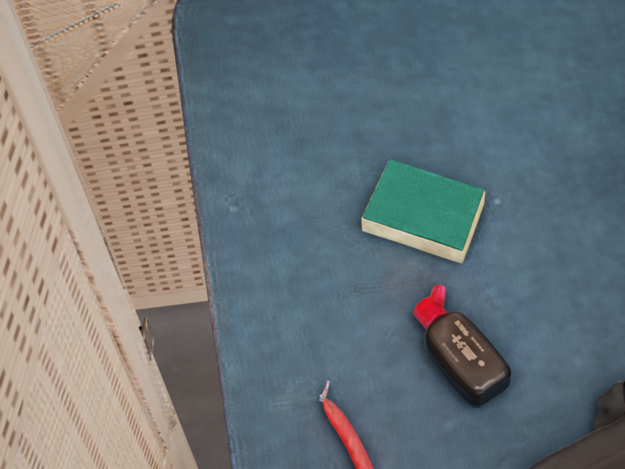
Depth of the spot at <165, 27> from the viewer in centimetres?
164.0

how about the dark brown bottle located at <475, 383>, is it farther than 69 cm from the camera
Write 1 for yes and 0 for no.
1

When you look at this picture and think about how far things are from the camera, which would you say is nearer, the spot at <52, 380> or the spot at <10, 125>?
spot at <10, 125>

Give an estimate of the distance between the dark brown bottle located at <475, 383> and the spot at <52, 380>. Use centimetres.
41.9

